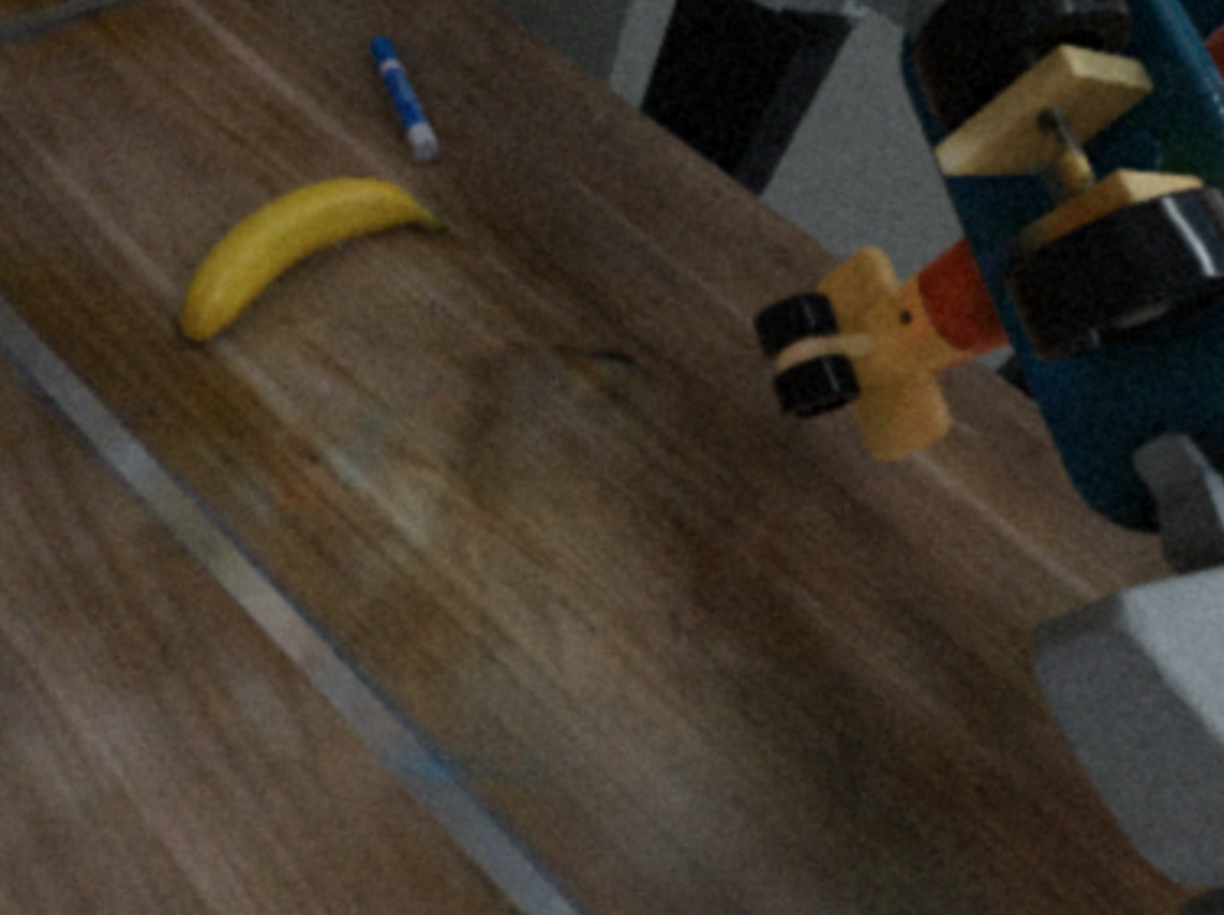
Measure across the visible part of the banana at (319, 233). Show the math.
True size: about 15.6 cm
Endpoints: (185, 294), (408, 194)
Apparent size = sqrt((408 - 185)^2 + (294 - 194)^2) = 244 px
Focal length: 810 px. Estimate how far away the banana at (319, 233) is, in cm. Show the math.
Distance from the camera = focal length * true size / apparent size = 810 * 15.6 / 244 = 51.8 cm
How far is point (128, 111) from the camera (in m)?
0.563
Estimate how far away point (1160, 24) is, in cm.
26.6
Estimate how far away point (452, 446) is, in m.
0.468
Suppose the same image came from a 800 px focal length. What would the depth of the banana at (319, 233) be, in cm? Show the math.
Distance from the camera = focal length * true size / apparent size = 800 * 15.6 / 244 = 51.1 cm
